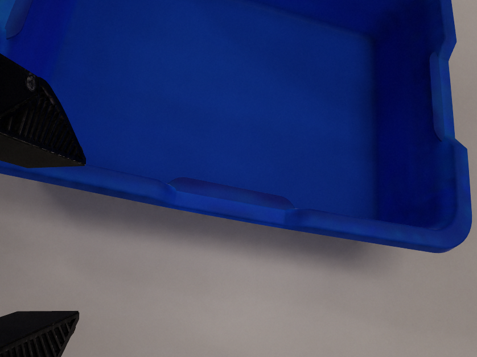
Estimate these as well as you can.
Operator: What's the vertical misalignment between the gripper heading and the spot at (463, 188), seen in the wrist cam? Tell me briefly.
Robot: A correction of 3.0 centimeters up.
Operator: how far left or right do the fingers have to go to be in line with the spot at (463, 188)
Tell me briefly.
Robot: Approximately 21.4 centimeters to the right.
Operator: Across and up/down, how far is the spot at (198, 97) from where the TCP is pointing? Tell me briefly.
Robot: That's 2.9 centimeters to the right and 10.7 centimeters up.
Operator: If the end effector travels 40 centimeters straight along where it's pointed, does it stop short of the spot at (283, 38)?
Robot: no
Operator: alignment move for the spot at (283, 38)? Tell me briefly.
Robot: It needs 9.9 centimeters to the right and 17.2 centimeters up.
Operator: How far forward until the jaws are level with the spot at (463, 188)? Tell me briefly.
Robot: Approx. 13.0 centimeters.
